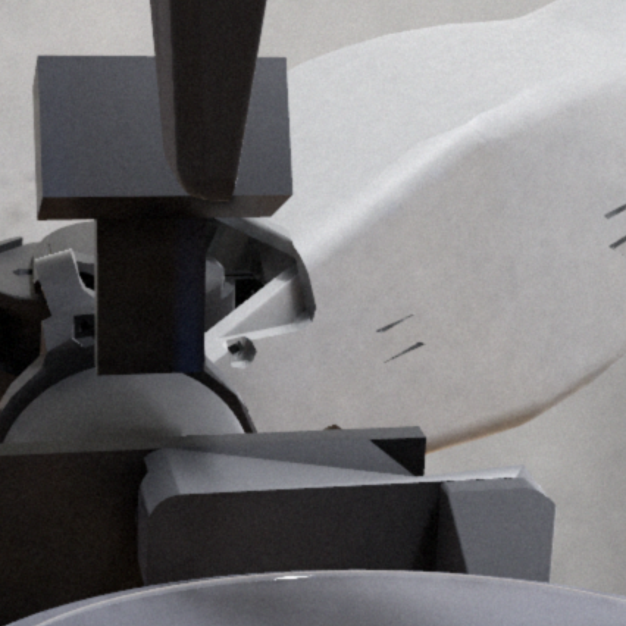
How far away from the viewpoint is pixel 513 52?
464 mm

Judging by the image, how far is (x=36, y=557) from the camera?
1.039 feet

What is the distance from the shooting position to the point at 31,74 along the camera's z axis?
96.9cm

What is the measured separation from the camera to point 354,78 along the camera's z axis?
47.2 centimetres

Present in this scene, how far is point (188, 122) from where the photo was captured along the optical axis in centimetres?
10.8

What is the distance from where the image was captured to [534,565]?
0.943 ft

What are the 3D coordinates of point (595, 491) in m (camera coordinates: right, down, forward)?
(0.187, 0.118, 1.131)

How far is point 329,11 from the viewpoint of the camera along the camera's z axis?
40.62 inches

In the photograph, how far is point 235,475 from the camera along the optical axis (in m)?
0.31

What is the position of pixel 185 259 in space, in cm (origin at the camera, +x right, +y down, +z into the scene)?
(-2.4, -1.0, 32.0)

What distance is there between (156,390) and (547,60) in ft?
0.52

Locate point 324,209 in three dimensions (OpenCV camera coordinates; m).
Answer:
(0.003, -0.025, 0.415)

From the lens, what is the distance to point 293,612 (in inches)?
7.23

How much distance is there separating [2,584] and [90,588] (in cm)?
1.6
